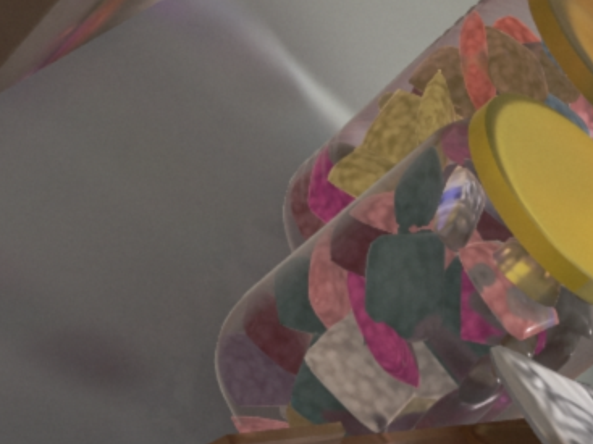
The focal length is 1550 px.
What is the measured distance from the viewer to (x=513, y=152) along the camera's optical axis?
66.6cm

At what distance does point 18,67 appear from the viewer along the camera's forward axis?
0.747 m

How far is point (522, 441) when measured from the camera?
605 mm

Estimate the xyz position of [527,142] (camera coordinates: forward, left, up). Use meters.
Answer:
(0.682, -0.102, 0.035)

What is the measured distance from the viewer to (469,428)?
584mm

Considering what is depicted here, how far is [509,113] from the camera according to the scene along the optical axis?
68.9 centimetres

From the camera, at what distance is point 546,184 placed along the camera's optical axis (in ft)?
2.195

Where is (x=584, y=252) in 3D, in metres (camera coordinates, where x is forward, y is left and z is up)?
(0.652, -0.121, -0.013)

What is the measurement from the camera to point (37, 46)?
0.740 metres

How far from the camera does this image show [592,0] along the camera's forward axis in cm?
80.8

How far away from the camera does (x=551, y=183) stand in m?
0.673

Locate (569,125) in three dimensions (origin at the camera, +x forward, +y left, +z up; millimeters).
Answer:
(726, -128, 45)
